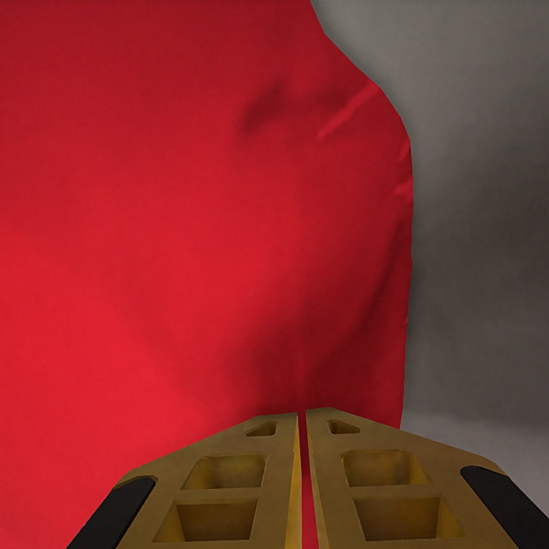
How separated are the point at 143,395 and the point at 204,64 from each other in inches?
2.42

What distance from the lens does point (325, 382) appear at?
0.282 feet

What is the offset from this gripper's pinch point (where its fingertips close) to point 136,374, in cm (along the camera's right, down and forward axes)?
(-3.2, -1.2, -0.7)

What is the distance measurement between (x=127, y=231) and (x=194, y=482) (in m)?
0.041

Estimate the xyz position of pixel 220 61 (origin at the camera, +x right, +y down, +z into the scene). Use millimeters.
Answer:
(-8, -30, 64)

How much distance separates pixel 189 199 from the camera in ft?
0.228

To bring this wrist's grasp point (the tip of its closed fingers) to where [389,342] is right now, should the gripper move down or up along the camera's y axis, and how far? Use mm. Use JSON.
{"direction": "up", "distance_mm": 19}

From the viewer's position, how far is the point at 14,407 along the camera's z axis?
98 mm

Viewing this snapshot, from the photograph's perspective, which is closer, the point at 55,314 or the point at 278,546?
the point at 278,546

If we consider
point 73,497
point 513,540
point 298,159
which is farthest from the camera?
point 73,497

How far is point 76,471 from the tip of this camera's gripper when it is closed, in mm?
53

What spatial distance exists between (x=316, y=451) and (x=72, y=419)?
5.5cm

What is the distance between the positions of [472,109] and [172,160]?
0.048 metres

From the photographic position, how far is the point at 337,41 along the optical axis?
2.87 inches

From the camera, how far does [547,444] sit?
0.096 m

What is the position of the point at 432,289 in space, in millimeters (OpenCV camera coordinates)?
(30, 3, 87)

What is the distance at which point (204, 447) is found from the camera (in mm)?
75

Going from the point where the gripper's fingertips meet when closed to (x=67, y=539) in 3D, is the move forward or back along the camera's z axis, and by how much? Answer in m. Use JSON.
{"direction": "forward", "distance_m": 0.020}

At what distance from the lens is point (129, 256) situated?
0.076 m

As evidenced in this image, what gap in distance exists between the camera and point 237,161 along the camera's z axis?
68 mm

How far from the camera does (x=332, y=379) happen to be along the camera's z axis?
86 mm

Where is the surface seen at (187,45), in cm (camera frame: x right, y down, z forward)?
(-1.2, -3.2, 6.4)

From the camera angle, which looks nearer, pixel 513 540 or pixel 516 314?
pixel 513 540

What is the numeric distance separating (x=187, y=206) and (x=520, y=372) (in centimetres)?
7.2

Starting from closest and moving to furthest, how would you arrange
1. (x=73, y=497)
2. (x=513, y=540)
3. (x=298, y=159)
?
(x=513, y=540)
(x=298, y=159)
(x=73, y=497)

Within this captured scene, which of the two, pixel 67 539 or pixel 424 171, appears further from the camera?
pixel 67 539
